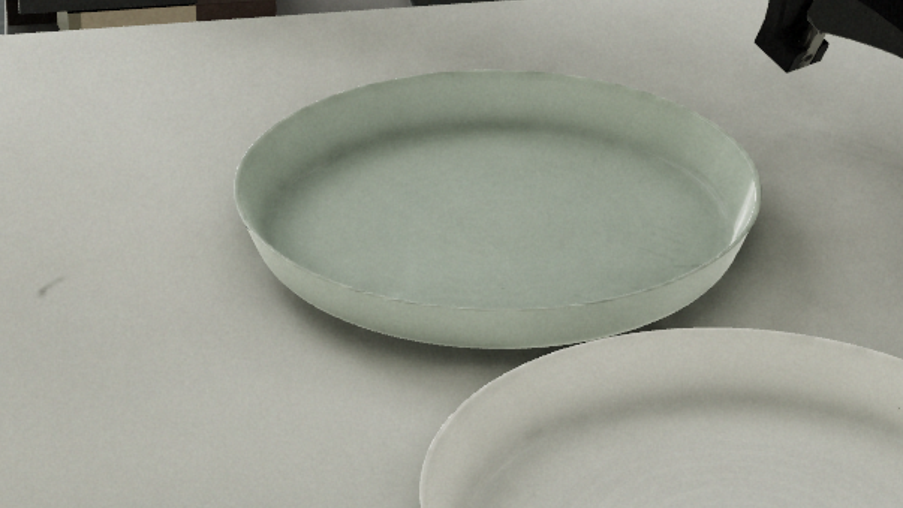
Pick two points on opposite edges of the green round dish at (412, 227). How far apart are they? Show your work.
Physical span ~ 18.3 cm
Edges: (236, 209), (758, 209)
Apparent span = 758 - 236 = 522 px
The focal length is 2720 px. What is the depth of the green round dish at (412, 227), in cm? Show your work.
Distance from the camera = focal length * physical span / apparent span = 2720 * 18.3 / 522 = 95.4 cm
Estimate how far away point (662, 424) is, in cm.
84.4
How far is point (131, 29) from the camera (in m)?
1.142
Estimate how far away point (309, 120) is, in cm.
101.4
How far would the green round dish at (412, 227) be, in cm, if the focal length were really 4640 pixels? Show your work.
Distance from the camera = focal length * physical span / apparent span = 4640 * 18.3 / 522 = 162.7 cm
